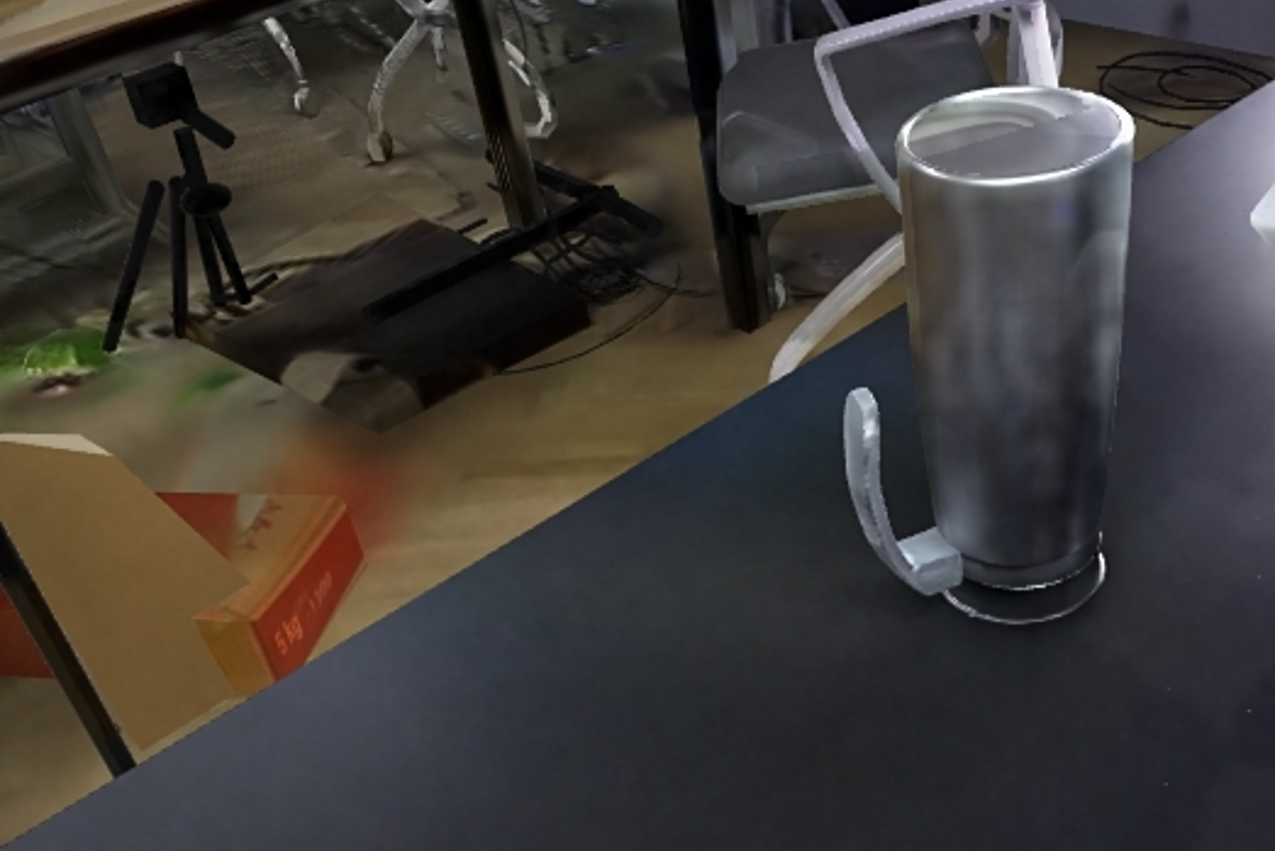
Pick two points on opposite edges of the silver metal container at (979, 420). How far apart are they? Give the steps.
True span ≈ 24.2 cm
Opposite edges: (965, 611), (1005, 88)
Apparent span = sqrt((1005 - 965)^2 + (611 - 88)^2) = 525 px
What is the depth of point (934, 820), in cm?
58.6
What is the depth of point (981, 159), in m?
0.547
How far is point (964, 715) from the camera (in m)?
0.631
